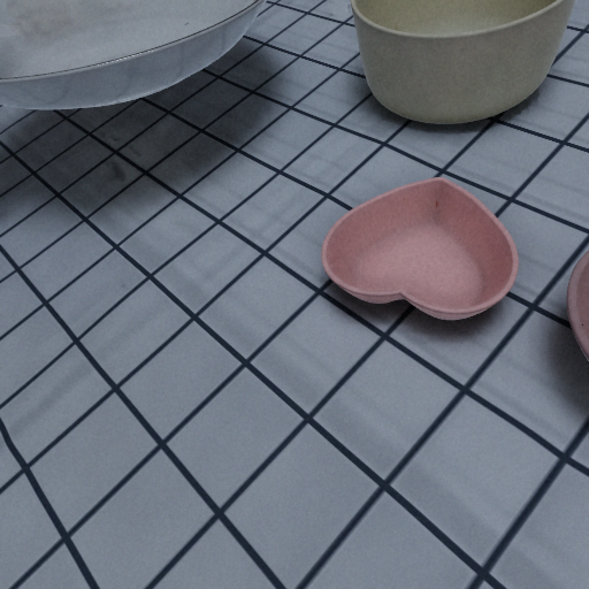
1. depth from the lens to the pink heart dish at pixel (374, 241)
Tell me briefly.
Approximately 215mm.
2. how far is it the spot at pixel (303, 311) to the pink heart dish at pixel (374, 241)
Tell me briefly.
My estimate is 46mm.
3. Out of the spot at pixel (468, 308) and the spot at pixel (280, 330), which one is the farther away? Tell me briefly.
The more distant is the spot at pixel (280, 330).
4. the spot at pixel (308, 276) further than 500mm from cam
No
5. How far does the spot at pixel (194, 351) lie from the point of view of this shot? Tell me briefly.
Looks like 211mm.
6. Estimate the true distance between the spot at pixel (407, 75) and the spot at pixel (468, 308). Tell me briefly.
roughly 130mm
